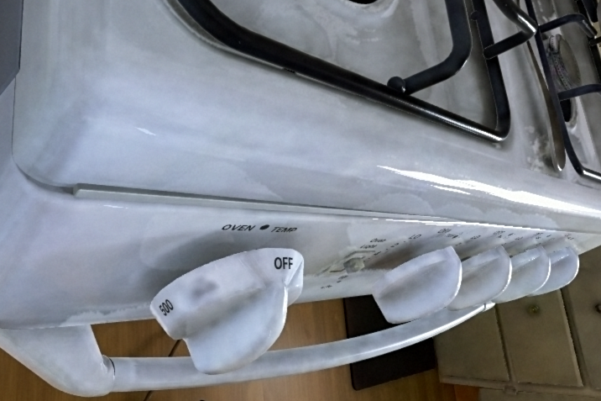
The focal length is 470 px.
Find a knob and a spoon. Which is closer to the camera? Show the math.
Knob: at (216, 300), depth ≈ 15.7 cm
Spoon: at (551, 125), depth ≈ 29.5 cm
Depths: 15.7 < 29.5
Closer to the camera: knob
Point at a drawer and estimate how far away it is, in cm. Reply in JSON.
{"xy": [598, 312], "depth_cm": 142.8}
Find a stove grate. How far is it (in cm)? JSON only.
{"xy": [247, 42], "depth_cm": 13.3}
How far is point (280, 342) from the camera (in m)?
1.33
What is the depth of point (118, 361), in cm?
24.3
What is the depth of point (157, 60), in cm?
11.2
